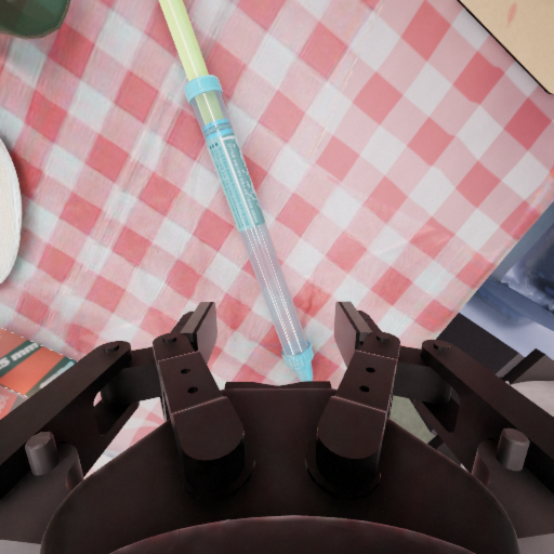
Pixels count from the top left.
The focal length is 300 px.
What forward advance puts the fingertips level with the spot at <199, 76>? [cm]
13.3cm
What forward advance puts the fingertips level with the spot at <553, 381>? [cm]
13.9cm
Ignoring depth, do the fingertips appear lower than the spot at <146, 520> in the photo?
Nope
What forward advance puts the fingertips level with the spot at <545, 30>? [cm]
15.0cm
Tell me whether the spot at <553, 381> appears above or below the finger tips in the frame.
Below
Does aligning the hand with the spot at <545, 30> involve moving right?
Yep
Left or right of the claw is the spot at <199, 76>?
Left
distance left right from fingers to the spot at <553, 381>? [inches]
Right by 12.2in
